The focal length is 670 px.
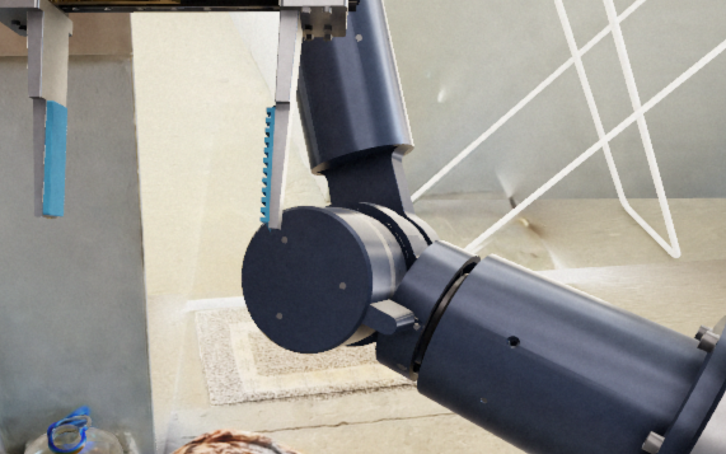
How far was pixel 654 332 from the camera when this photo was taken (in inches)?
15.81

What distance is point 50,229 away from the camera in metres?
0.922

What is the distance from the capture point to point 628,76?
2.015 meters

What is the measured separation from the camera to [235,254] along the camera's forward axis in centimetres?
216.7

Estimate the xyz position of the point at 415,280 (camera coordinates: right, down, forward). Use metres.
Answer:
(0.027, 0.035, 0.429)

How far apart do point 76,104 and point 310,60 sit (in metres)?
0.460

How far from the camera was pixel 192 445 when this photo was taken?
4.343 ft

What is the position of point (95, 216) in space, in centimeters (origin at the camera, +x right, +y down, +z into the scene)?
(-39.7, -1.6, 93.6)

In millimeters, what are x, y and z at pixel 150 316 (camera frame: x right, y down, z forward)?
(-624, 259, 1852)

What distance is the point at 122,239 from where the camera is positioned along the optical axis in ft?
3.185

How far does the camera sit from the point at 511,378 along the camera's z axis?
15.55 inches

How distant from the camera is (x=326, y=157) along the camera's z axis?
521 millimetres

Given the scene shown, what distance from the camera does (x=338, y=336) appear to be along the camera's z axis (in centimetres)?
40.9
